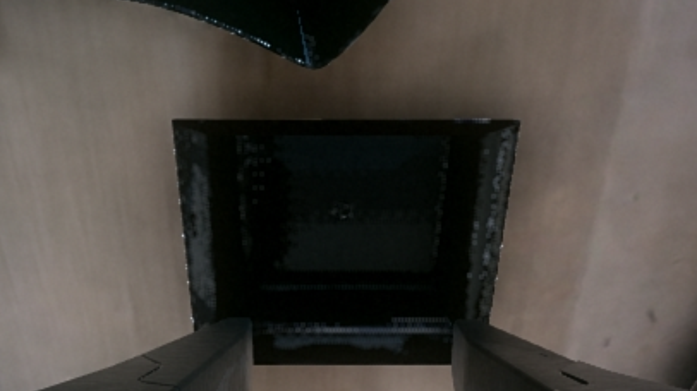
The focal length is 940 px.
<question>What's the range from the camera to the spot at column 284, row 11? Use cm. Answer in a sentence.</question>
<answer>From the viewpoint of this photo, the spot at column 284, row 11 is 14.2cm away.</answer>
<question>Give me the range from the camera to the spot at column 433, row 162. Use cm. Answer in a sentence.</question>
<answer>The spot at column 433, row 162 has a depth from the camera of 19.0cm.</answer>
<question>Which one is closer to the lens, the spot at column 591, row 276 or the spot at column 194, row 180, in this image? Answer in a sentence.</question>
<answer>Between the spot at column 591, row 276 and the spot at column 194, row 180, the one that comes first in depth is the spot at column 194, row 180.</answer>
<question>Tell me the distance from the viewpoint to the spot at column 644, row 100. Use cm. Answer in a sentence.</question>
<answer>Measured from the camera, the spot at column 644, row 100 is 18.6cm away.</answer>
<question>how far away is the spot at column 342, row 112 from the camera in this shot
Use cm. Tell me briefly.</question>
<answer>The spot at column 342, row 112 sits 18.6cm from the camera.</answer>
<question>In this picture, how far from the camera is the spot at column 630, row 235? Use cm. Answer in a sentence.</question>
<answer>The estimated depth of the spot at column 630, row 235 from the camera is 20.6cm.</answer>
